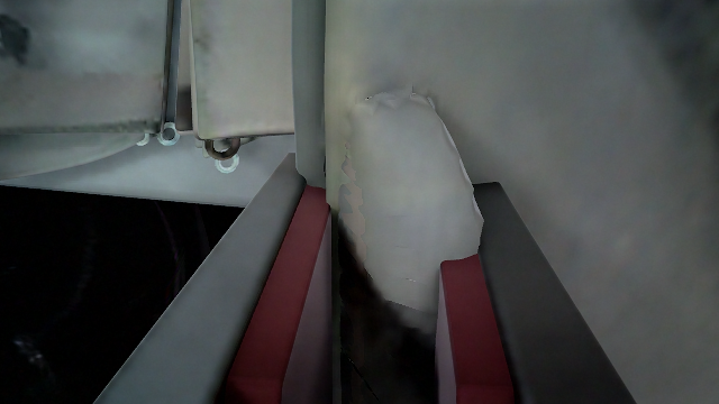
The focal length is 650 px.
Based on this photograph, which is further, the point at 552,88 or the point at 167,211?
the point at 167,211

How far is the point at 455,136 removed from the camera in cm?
6.1

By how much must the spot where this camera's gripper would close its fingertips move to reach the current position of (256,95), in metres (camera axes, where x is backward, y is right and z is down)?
(-0.134, -0.036, -0.041)

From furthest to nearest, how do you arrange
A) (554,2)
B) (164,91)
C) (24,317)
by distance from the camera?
(24,317) → (164,91) → (554,2)

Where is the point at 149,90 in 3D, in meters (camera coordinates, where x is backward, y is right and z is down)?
(-0.336, -0.108, -0.058)

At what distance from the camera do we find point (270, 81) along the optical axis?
21.0 cm

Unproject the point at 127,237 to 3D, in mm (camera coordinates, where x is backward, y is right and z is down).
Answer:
(-555, -199, 30)

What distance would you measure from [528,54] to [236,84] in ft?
0.53

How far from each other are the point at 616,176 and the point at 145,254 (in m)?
0.54

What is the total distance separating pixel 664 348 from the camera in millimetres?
80

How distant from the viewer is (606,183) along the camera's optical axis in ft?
0.23

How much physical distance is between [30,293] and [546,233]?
1.957ft

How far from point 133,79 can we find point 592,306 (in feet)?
0.99

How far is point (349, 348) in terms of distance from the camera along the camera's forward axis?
6.2cm

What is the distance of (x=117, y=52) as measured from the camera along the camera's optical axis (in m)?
0.32

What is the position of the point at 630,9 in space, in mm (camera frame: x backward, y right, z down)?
(-63, 26, -19)

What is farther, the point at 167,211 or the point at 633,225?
the point at 167,211

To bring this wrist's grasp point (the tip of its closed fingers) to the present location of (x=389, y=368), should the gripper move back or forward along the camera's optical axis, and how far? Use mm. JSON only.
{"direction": "back", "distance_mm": 22}

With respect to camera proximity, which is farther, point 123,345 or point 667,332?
point 123,345

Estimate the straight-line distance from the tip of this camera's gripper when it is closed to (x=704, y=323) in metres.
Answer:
0.04

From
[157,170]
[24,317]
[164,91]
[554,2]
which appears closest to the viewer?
[554,2]

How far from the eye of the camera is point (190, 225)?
24.68 inches

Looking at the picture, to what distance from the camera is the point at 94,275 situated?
0.56m

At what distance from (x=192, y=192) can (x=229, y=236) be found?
340mm

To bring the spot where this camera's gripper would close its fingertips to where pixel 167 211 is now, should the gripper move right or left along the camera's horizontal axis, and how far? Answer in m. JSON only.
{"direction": "left", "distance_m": 0.178}

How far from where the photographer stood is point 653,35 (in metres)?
0.07
